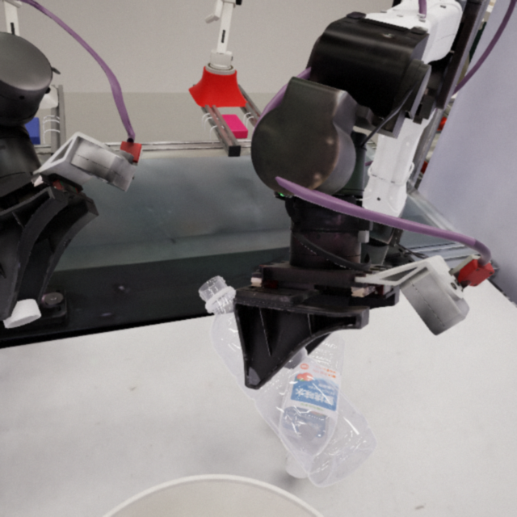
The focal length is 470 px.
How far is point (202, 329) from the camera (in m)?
0.71
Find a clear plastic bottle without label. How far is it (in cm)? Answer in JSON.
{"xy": [296, 409], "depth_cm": 36.7}
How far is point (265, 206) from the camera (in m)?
1.00
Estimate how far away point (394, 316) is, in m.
0.78
